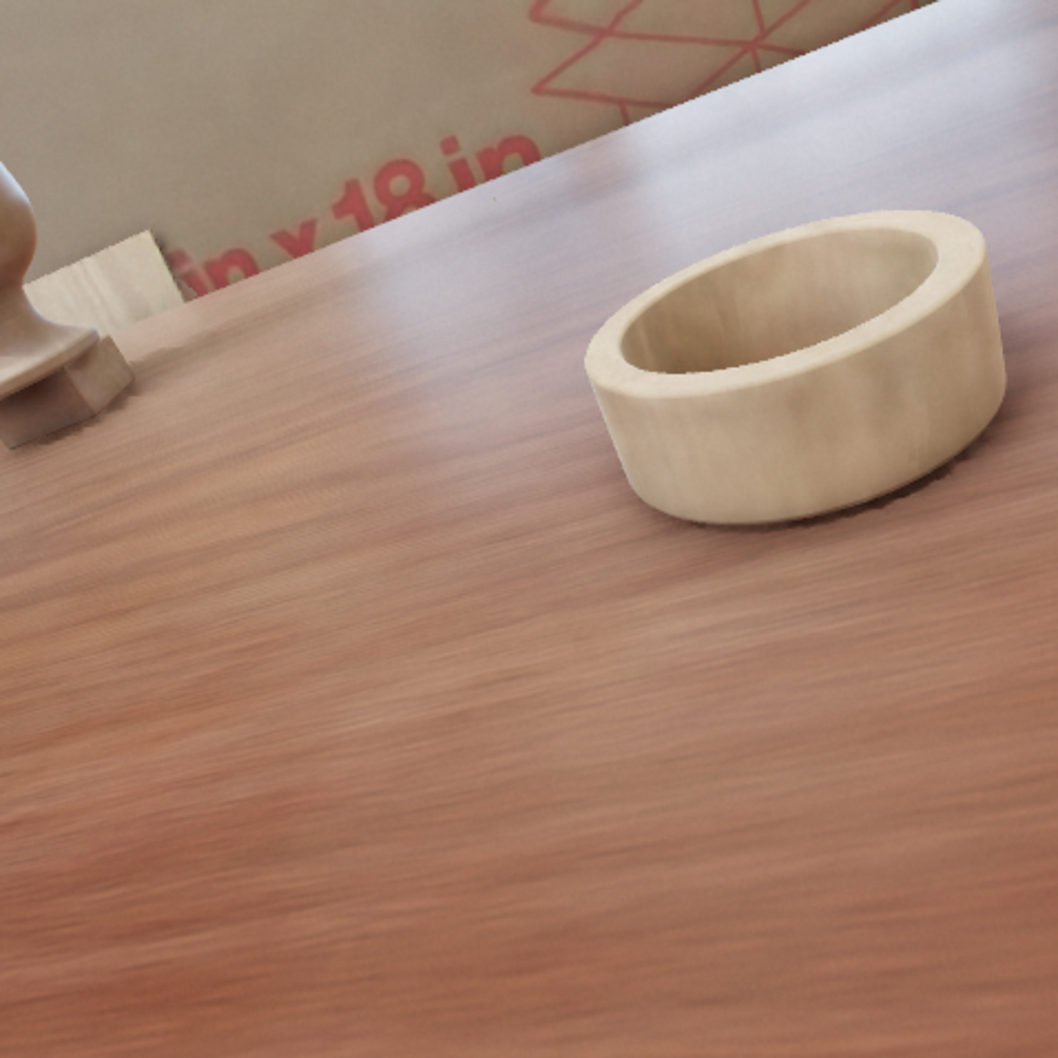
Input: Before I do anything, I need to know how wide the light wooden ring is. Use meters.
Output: 0.037 m.
